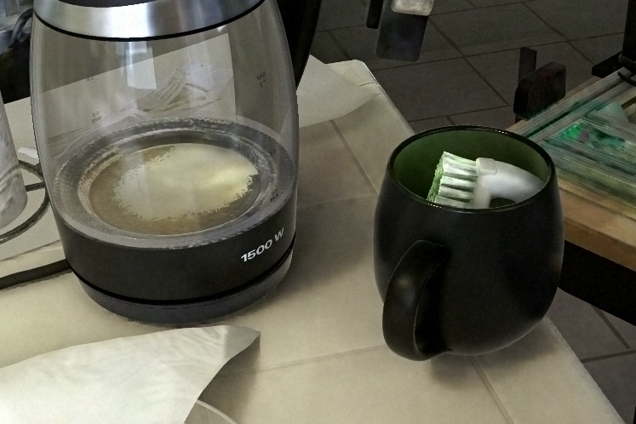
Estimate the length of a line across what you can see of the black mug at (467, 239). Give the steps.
True size ≈ 12.8 cm
Edge pixels: (454, 125), (481, 354)
Apparent size = √((481 − 454)² + (354 − 125)²) = 231 px
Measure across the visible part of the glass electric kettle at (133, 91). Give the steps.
True size ≈ 15.3 cm
Edge pixels: (30, 94), (297, 87)
Apparent size = √((297 − 30)² + (94 − 87)²) = 267 px
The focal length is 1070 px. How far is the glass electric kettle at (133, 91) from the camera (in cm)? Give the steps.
Distance = focal length × true size / apparent size = 1070 × 15.3 / 267 = 61.3 cm
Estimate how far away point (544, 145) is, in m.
1.105
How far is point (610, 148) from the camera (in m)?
1.135
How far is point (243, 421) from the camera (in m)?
0.576
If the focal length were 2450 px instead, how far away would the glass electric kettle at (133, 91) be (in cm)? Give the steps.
Distance = focal length × true size / apparent size = 2450 × 15.3 / 267 = 140.4 cm
